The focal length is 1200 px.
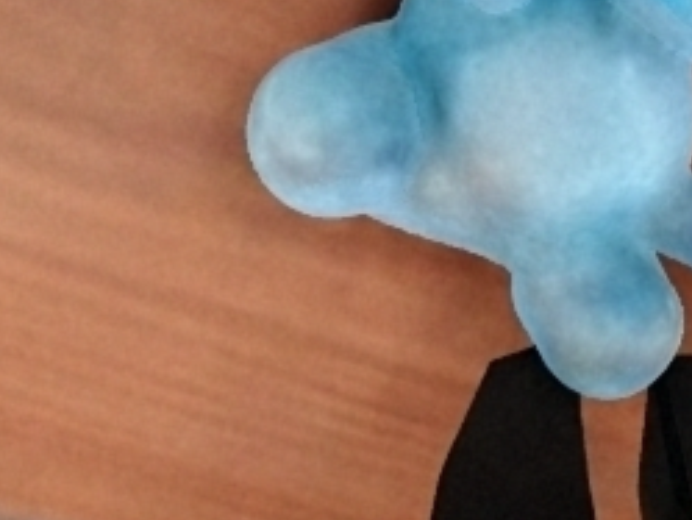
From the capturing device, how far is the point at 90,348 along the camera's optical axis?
18.5cm

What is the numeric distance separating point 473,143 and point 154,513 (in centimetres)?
9.8

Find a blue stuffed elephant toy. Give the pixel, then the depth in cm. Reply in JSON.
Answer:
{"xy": [546, 129], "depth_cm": 12.5}

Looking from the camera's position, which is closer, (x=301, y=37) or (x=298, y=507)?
(x=301, y=37)

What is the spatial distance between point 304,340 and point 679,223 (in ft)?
0.22

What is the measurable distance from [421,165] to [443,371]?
0.170ft

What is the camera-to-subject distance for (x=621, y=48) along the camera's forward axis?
127mm

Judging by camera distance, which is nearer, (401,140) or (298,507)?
(401,140)

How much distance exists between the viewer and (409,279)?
0.572 feet

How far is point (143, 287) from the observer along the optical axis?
180mm

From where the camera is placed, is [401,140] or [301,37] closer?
[401,140]

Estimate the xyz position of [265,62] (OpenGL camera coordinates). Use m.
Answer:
(-0.010, 0.026, -0.162)

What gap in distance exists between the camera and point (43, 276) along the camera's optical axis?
0.18 metres

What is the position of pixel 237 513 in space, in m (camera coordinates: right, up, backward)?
(-0.017, -0.041, -0.197)

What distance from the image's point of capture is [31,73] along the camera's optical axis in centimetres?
16.6

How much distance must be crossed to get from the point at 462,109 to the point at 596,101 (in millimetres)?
15

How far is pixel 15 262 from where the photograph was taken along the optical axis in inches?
7.09

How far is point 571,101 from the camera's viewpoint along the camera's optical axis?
125 millimetres
